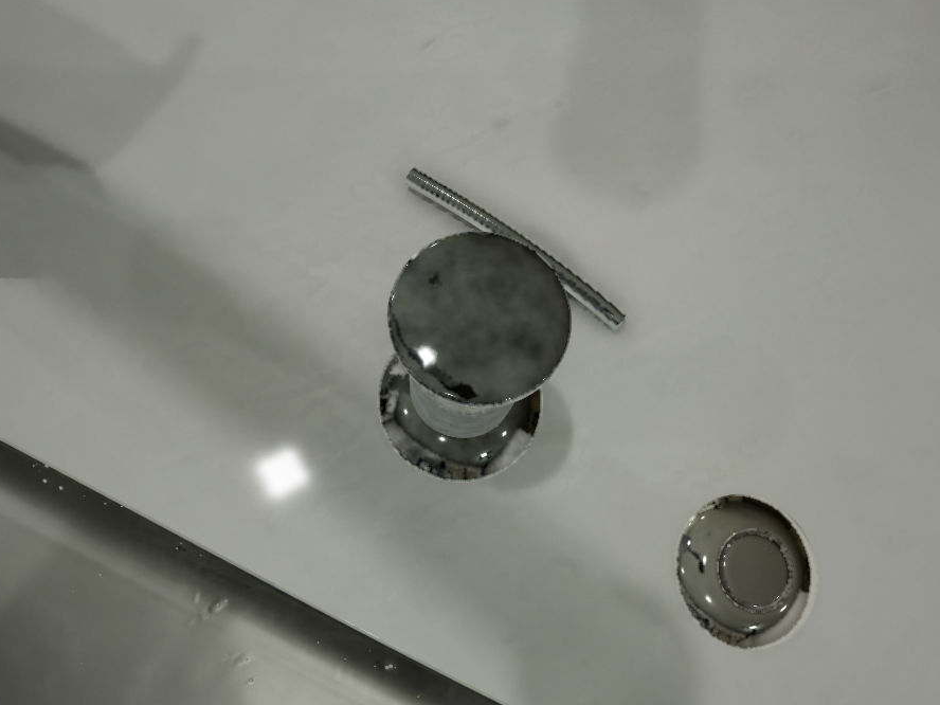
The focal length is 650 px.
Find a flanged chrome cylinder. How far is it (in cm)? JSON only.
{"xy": [499, 328], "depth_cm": 13.2}
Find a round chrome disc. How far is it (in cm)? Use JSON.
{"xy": [746, 567], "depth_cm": 20.0}
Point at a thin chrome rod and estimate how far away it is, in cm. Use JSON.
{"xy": [469, 211], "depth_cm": 21.6}
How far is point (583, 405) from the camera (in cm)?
21.3
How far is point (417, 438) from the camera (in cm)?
19.6
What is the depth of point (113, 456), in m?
0.189
